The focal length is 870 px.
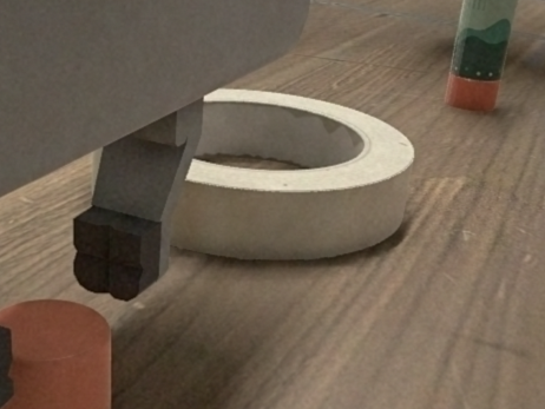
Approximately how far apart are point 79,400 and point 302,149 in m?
0.197

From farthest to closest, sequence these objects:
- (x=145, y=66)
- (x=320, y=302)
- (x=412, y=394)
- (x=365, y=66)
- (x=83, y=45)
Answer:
(x=365, y=66) → (x=320, y=302) → (x=412, y=394) → (x=145, y=66) → (x=83, y=45)

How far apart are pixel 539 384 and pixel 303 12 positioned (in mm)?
114

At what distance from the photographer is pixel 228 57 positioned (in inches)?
7.52

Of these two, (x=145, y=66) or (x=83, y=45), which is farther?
(x=145, y=66)

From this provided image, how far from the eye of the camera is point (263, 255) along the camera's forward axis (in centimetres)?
27.1

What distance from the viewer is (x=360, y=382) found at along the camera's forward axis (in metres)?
0.213

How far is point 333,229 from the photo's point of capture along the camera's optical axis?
0.275 metres

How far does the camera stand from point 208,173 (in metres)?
0.271

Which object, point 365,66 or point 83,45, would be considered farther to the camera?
point 365,66

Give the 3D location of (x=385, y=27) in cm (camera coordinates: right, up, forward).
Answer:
(8.3, 13.0, 66.3)

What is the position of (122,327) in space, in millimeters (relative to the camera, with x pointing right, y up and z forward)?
(-40, -32, 226)

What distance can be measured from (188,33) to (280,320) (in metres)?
0.095

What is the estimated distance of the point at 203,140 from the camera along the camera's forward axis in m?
0.353

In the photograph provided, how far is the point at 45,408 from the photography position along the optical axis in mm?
170

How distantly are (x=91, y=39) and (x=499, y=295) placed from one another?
16.8 centimetres

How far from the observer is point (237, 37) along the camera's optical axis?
0.637 feet
